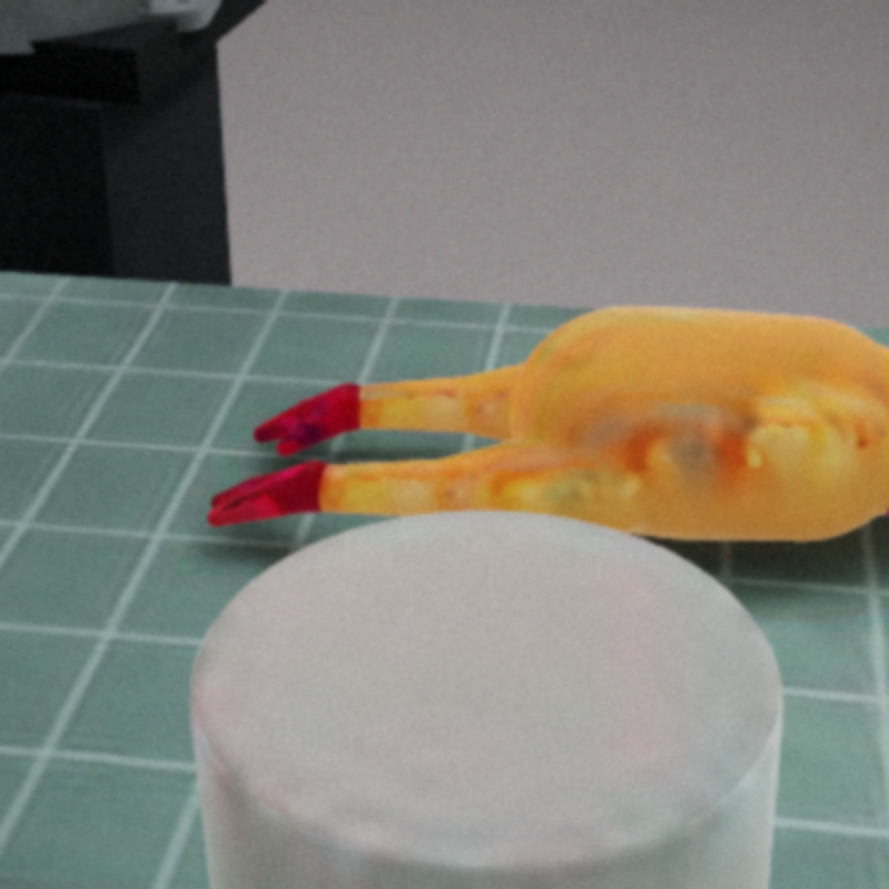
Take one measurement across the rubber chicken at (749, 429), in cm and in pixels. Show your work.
Actual size ≈ 6.1 cm
Edge pixels: (745, 540), (754, 313)
Apparent size = √((754 - 745)² + (540 - 313)²) = 227 px
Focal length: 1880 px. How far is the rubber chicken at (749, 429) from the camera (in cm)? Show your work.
Depth = focal length × actual size / apparent size = 1880 × 6.1 / 227 = 50.5 cm
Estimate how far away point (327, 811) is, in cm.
17.0
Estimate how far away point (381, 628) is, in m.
0.195
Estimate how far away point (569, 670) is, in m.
0.189
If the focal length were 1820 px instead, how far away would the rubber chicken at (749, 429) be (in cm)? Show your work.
Depth = focal length × actual size / apparent size = 1820 × 6.1 / 227 = 48.9 cm
